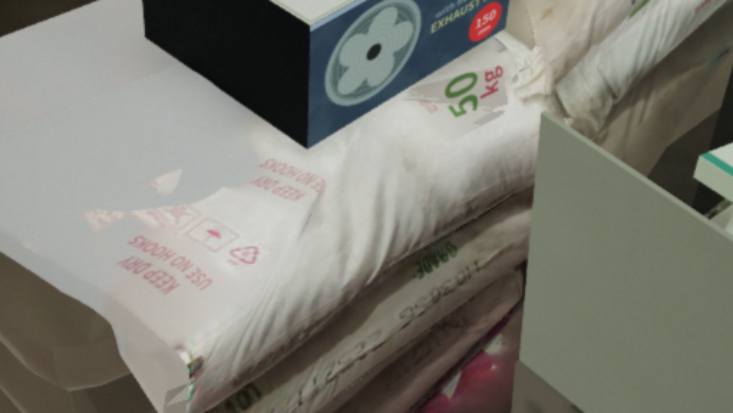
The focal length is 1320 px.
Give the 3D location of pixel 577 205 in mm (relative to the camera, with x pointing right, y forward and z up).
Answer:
(169, 1049, 1)

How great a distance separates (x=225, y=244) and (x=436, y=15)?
0.423m

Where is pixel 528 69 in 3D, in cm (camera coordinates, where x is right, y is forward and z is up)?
(23.5, 190.1, 19.8)

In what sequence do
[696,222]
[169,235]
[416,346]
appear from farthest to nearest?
1. [416,346]
2. [169,235]
3. [696,222]

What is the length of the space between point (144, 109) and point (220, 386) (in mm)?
399

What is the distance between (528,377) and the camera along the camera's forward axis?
1.243 m

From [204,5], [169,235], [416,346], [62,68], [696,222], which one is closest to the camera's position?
[696,222]

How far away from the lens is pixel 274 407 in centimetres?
177.2

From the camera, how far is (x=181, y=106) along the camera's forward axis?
1.789 meters

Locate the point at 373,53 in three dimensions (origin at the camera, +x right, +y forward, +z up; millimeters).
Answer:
(9, 1705, 198)

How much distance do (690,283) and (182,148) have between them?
35.68 inches

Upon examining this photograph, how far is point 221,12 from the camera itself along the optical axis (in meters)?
1.717

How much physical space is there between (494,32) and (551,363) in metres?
0.773

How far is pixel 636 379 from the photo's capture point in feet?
3.642

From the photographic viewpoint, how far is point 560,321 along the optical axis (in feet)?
3.799

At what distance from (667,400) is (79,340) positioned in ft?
2.784

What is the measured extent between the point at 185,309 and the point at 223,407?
20.9 centimetres

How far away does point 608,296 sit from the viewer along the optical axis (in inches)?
42.47

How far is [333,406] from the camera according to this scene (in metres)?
1.986

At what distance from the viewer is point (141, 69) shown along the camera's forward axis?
191.5 cm

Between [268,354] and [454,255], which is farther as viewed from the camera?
[454,255]

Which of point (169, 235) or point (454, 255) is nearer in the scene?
point (169, 235)

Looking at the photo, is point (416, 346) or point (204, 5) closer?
point (204, 5)
